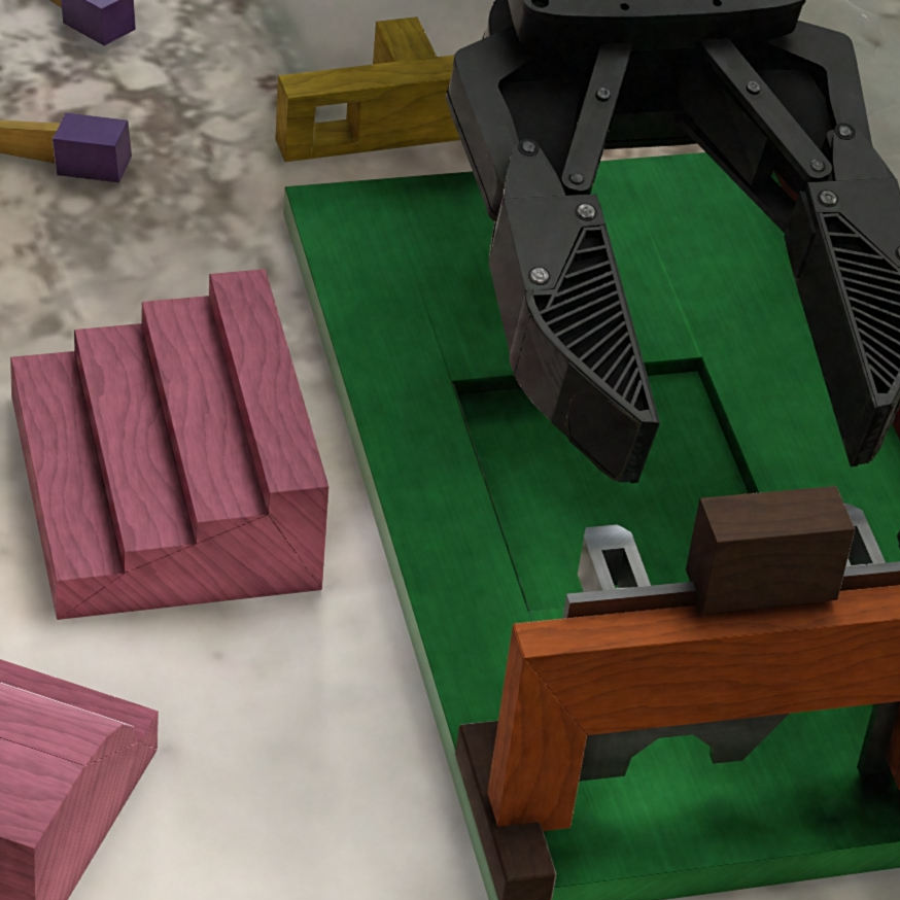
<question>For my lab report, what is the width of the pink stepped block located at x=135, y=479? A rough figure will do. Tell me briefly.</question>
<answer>Probably around 0.08 m.</answer>
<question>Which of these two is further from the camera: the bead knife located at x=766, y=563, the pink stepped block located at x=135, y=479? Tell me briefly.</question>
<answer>The pink stepped block is more distant.</answer>
